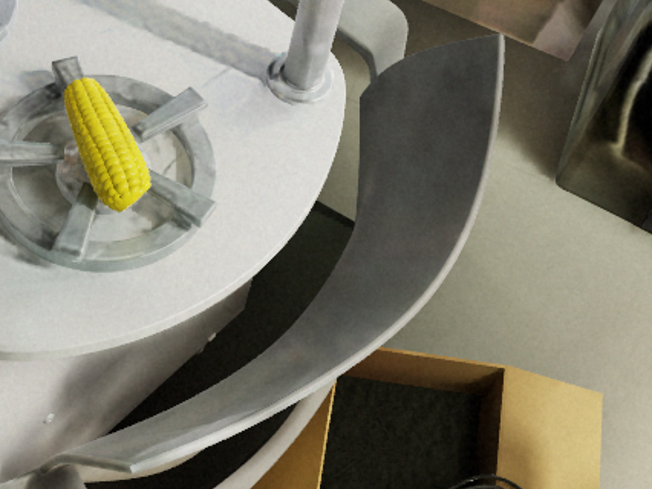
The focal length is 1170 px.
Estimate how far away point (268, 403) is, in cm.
74.0
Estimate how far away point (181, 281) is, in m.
0.65
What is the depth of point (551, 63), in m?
1.98
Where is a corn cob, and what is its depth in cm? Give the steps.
Location: (91, 112)
Endpoints: (79, 155), (129, 130)
Size in pixels = sqrt((129 - 79)**2 + (155 - 130)**2) = 56 px
Actual size ~ 3.0 cm
Distance = focal length * actual size / size in pixels = 1170 * 3.0 / 56 = 62.7 cm
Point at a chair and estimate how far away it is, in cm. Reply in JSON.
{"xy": [175, 451], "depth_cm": 70.9}
